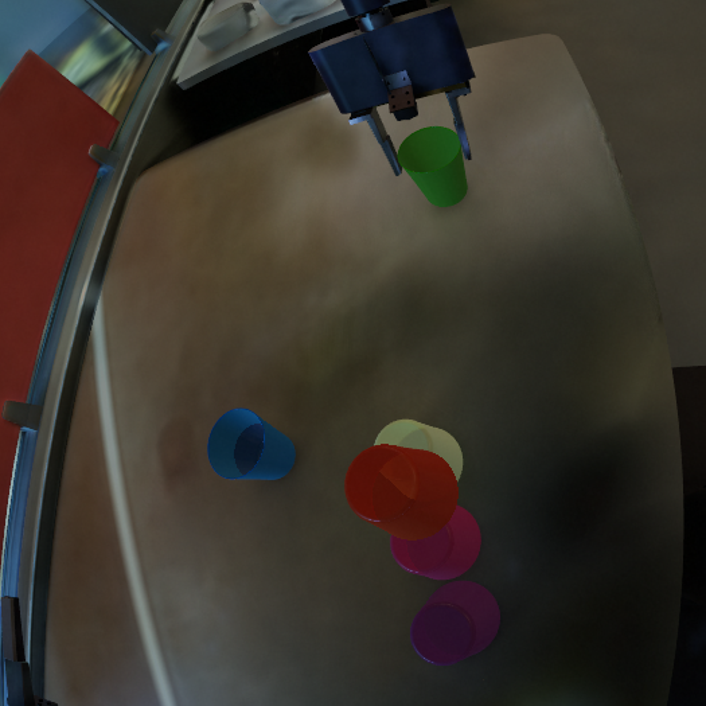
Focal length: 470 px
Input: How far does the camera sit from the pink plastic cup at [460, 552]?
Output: 382 millimeters
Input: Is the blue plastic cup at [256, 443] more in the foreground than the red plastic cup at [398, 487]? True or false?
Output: false
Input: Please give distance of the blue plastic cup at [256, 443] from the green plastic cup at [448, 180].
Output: 382 millimeters
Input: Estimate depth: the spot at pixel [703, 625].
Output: 509 millimeters
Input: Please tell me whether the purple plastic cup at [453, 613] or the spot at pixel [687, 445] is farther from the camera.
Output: the spot at pixel [687, 445]
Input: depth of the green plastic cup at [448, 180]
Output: 534 millimeters
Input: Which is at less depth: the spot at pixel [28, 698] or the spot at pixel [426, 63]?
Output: the spot at pixel [28, 698]
